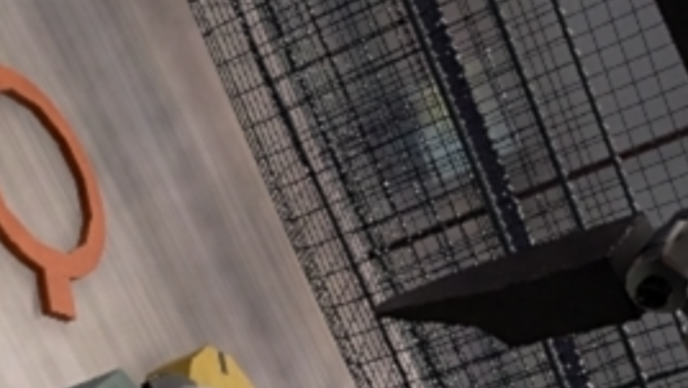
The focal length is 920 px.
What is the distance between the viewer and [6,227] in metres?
0.242

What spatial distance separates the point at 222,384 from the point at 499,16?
0.191 metres

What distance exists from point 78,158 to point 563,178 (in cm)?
20.5

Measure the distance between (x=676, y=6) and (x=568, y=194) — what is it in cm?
26.9

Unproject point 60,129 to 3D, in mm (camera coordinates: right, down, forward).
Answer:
(-92, -20, 295)

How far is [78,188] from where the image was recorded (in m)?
0.297

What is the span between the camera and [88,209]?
0.962 feet

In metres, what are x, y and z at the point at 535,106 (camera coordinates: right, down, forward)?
(0.078, -0.035, 0.394)

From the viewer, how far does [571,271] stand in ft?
0.534

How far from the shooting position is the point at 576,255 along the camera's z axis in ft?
0.548

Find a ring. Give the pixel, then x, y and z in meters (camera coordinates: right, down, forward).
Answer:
[16,237], at (-0.090, 0.012, 0.245)

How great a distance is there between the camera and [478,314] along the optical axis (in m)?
0.178

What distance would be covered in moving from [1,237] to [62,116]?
0.068m

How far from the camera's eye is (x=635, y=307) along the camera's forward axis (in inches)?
6.30

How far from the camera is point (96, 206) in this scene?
11.69 inches
